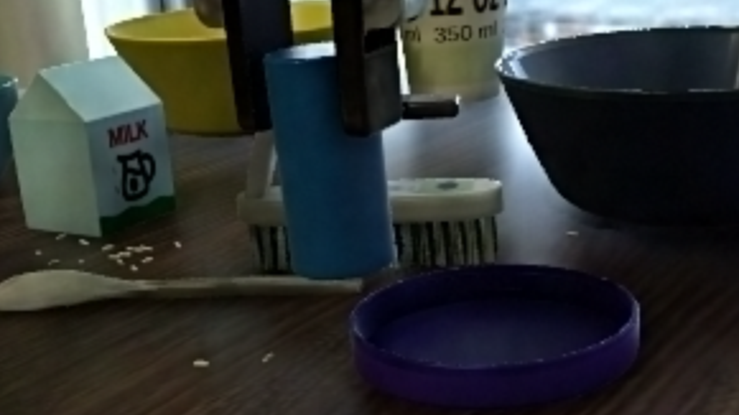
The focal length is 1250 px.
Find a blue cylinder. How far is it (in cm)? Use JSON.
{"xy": [314, 202], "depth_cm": 33.1}
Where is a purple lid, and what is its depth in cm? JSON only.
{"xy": [493, 355], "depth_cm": 40.5}
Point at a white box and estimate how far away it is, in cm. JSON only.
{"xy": [123, 182], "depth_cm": 57.9}
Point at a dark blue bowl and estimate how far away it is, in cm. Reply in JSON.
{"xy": [661, 126], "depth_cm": 48.3}
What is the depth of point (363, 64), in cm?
31.4
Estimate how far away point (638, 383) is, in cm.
38.5
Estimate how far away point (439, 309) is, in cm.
44.9
